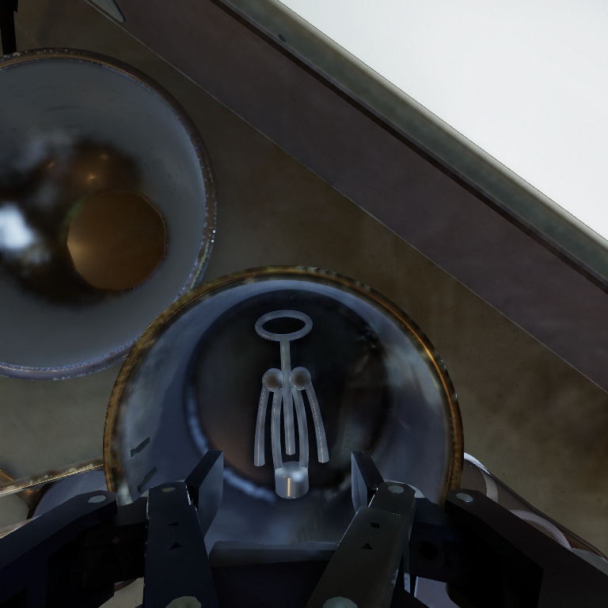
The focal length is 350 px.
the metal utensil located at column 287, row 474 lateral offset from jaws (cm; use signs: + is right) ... -0.4
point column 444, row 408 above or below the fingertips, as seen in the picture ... above
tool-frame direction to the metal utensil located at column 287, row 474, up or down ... down
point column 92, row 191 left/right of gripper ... left
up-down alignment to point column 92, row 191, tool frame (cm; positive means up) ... 17.5
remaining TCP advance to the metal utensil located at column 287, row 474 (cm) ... 8.9
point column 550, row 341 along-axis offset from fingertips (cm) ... 10.5
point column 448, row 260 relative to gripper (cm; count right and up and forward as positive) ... (11.5, 11.5, 9.7)
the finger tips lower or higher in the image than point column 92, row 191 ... lower
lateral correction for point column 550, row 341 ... right
